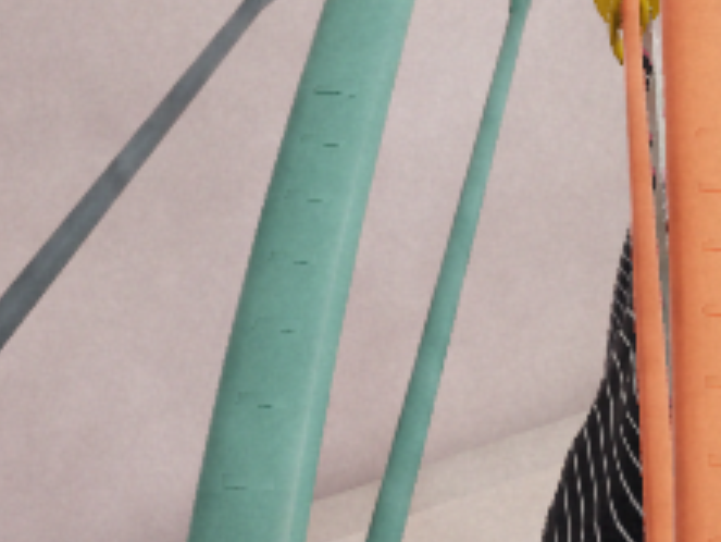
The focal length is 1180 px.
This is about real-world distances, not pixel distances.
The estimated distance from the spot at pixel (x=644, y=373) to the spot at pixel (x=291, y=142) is 9.8 centimeters.
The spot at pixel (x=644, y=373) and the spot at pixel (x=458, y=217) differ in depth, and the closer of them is the spot at pixel (x=644, y=373).
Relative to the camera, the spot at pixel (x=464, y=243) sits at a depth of 24.1 centimeters.
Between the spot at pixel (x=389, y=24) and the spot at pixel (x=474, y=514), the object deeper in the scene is the spot at pixel (x=474, y=514).
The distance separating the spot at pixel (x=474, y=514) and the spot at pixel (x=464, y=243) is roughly 54.7 centimeters.
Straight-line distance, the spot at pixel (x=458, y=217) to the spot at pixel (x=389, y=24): 11.3 centimeters.
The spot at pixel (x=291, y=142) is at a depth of 12.7 centimeters.
